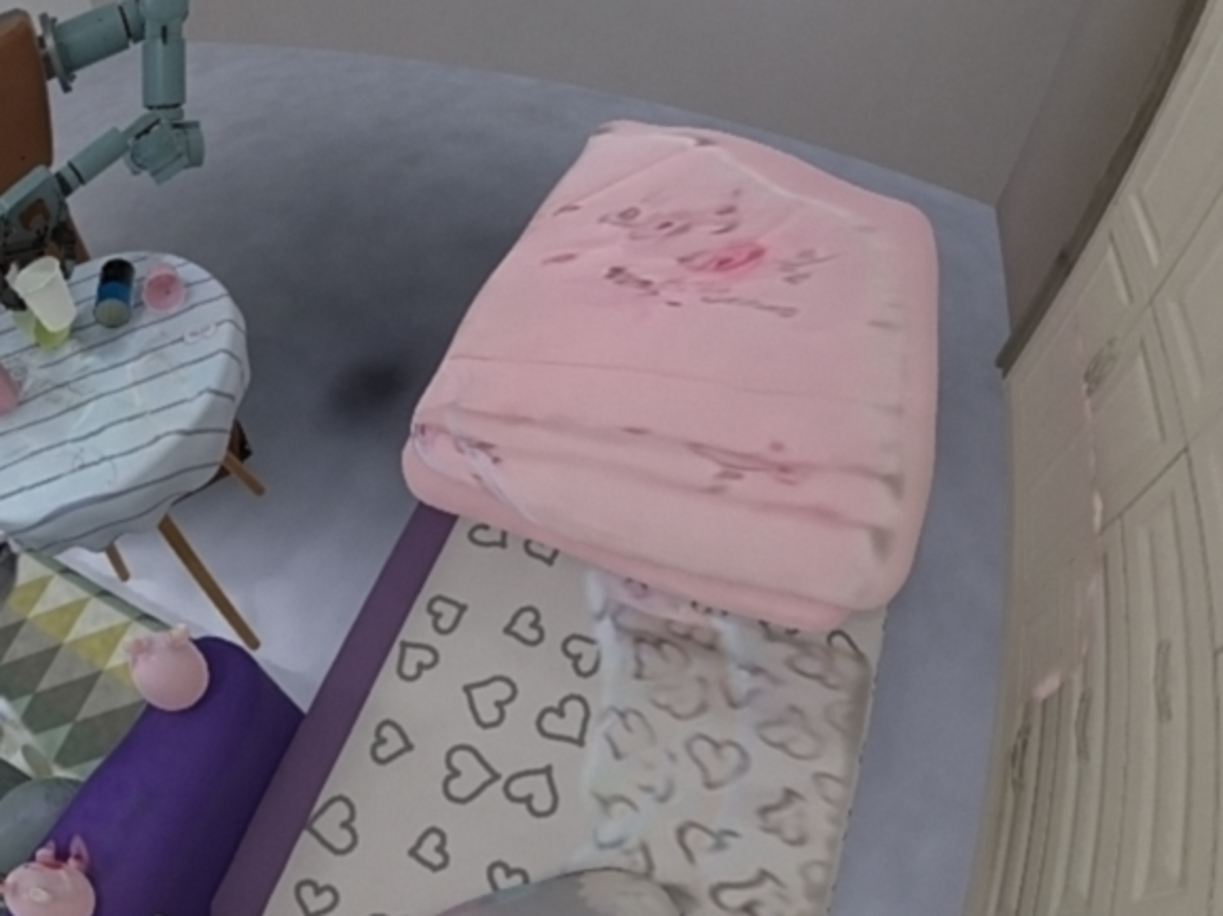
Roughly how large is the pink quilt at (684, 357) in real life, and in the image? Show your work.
Real size ≈ 89.0 cm
Edge pixels: (484, 284), (934, 449)
Apparent size = √((934 − 484)² + (449 − 284)²) = 479 px
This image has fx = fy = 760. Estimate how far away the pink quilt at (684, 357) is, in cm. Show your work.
Distance from the camera = focal length × real size / apparent size = 760 × 89.0 / 479 = 141.2 cm
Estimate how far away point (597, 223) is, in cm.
154.7
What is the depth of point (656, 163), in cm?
166.0
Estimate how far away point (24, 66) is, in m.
0.949
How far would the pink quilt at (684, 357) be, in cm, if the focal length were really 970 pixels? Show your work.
Distance from the camera = focal length × real size / apparent size = 970 × 89.0 / 479 = 180.2 cm
